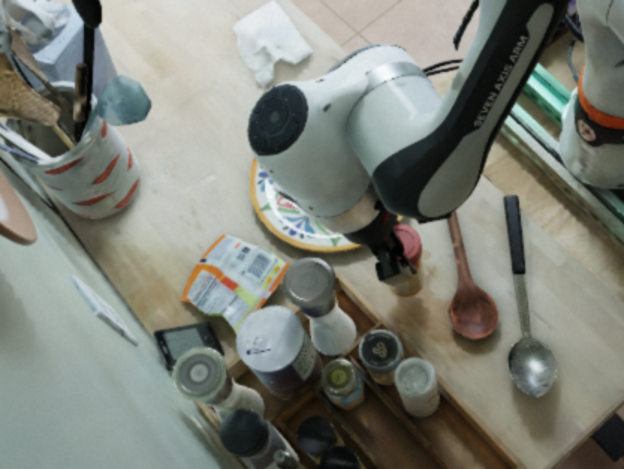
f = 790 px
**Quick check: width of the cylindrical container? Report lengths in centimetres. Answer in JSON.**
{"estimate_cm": 8.1}

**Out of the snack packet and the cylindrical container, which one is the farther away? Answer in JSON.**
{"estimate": "snack packet"}

